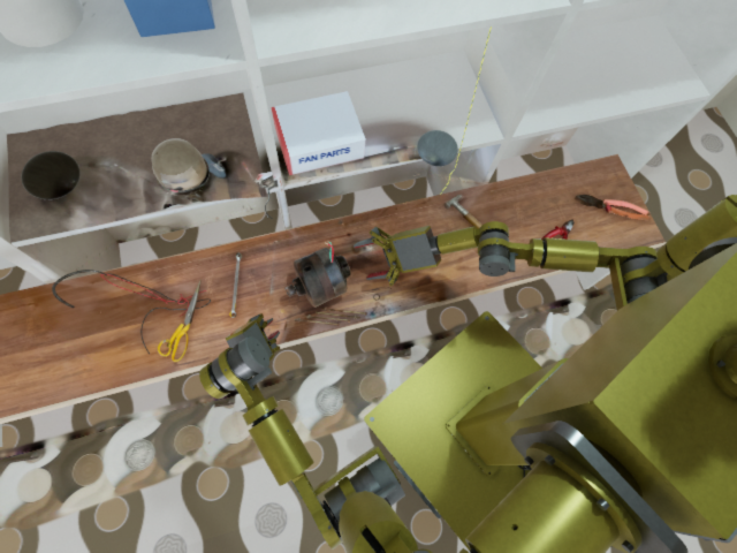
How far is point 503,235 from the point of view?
3.382 ft

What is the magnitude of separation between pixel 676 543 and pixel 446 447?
91.7 cm

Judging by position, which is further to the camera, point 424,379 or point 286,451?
point 424,379

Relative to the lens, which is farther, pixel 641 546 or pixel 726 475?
pixel 641 546

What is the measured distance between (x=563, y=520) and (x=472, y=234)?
67.4 cm

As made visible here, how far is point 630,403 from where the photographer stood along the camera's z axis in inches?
18.91

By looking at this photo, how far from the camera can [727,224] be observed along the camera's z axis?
787 millimetres

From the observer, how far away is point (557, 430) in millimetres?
495

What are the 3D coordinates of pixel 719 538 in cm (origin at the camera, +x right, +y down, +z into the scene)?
(32.3, 24.2, 44.8)

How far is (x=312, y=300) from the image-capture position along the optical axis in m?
1.199

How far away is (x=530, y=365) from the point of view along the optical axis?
1436mm

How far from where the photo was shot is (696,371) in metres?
0.496

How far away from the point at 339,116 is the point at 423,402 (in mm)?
805

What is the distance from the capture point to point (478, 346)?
1449 millimetres

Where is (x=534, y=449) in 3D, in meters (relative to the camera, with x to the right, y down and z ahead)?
(0.188, 0.196, 0.548)

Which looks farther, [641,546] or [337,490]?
[337,490]

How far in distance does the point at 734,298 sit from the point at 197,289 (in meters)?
1.128
